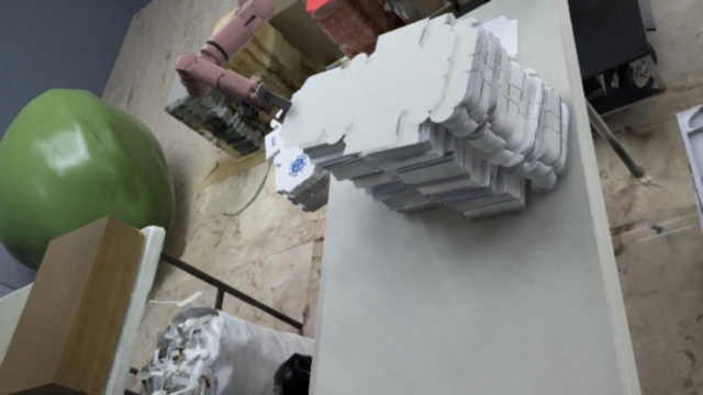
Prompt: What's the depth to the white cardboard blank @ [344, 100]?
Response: around 1.17m

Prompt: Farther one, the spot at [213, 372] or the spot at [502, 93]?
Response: the spot at [213, 372]

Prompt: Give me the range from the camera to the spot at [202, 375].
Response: around 1.69m

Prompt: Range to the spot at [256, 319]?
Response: around 2.70m

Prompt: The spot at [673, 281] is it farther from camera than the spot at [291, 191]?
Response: no

